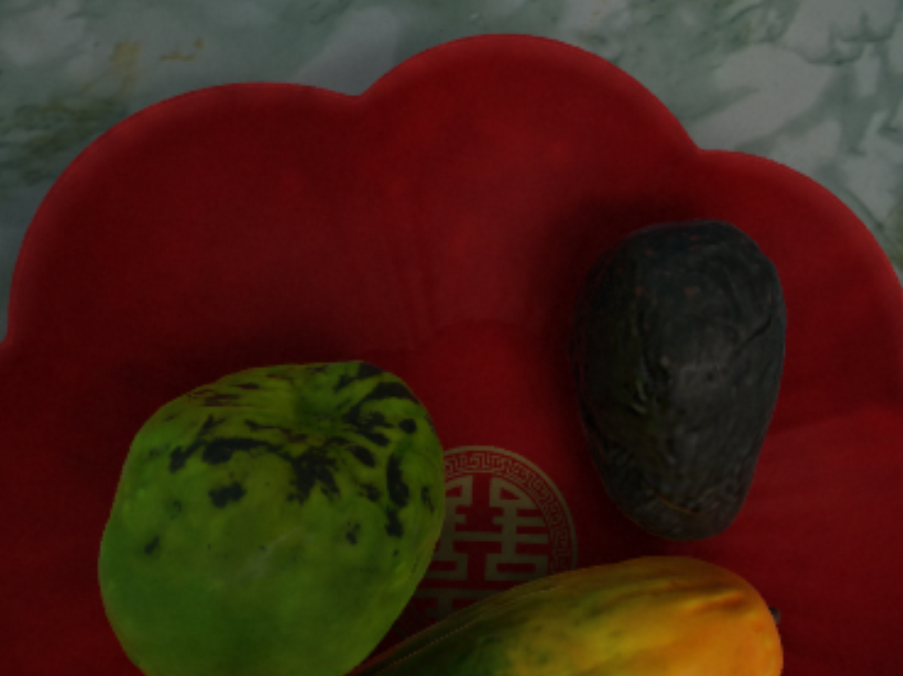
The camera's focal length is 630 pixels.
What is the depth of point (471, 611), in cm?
15.4
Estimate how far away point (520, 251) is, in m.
0.187
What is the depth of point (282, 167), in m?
0.154
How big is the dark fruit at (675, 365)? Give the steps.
Real span ~ 8.0 cm
Opposite edges: (675, 221), (675, 540)
Span in pixels = 540 - 221 = 319 px
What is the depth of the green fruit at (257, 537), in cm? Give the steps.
Real span ~ 5.8 cm
Opposite edges: (100, 553), (442, 519)
Span in pixels = sqrt((442 - 100)**2 + (553 - 519)**2) = 344 px
Depth = focal length * real span / span in pixels = 630 * 5.8 / 344 = 10.6 cm
